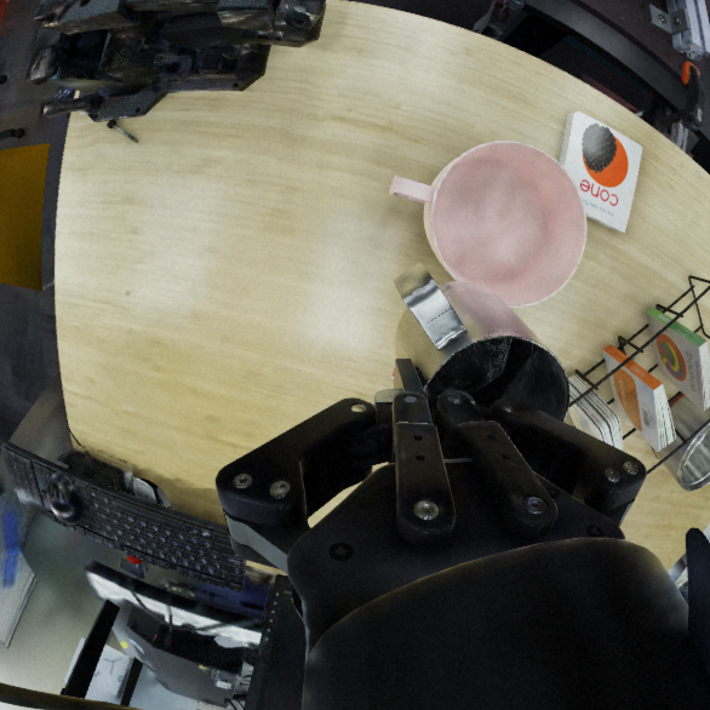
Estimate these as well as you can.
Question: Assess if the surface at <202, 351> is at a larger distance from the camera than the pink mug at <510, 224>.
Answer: yes

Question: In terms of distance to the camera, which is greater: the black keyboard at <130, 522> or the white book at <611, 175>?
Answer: the black keyboard

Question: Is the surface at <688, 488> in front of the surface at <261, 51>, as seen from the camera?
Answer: no

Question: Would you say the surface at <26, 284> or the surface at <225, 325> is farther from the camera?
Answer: the surface at <26, 284>

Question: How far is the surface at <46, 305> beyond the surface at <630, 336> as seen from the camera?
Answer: about 79.8 centimeters

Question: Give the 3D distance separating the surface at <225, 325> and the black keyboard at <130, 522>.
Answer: about 30.9 centimeters

